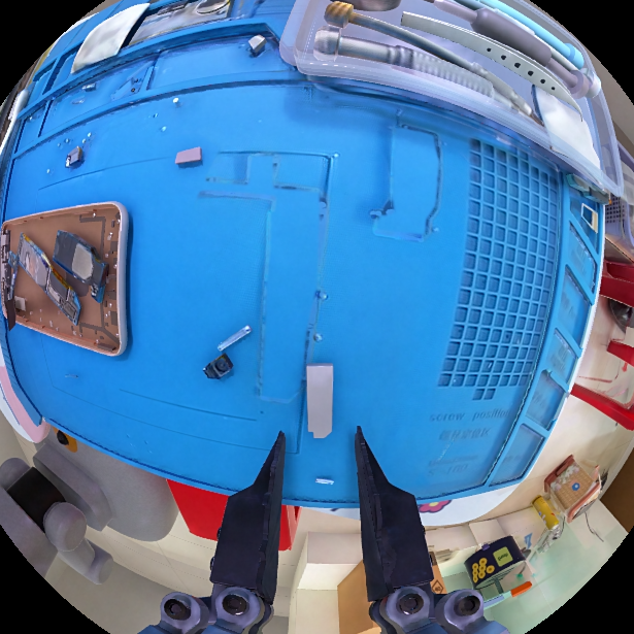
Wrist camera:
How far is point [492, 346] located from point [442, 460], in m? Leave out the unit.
0.07
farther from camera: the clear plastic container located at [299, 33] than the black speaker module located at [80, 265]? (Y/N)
N.
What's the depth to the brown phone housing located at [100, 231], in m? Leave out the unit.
0.09
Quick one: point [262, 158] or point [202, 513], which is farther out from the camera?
point [202, 513]
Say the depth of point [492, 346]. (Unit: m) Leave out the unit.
0.11
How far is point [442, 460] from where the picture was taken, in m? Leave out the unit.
0.12
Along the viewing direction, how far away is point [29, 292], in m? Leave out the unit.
0.10
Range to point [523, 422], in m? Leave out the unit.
0.12
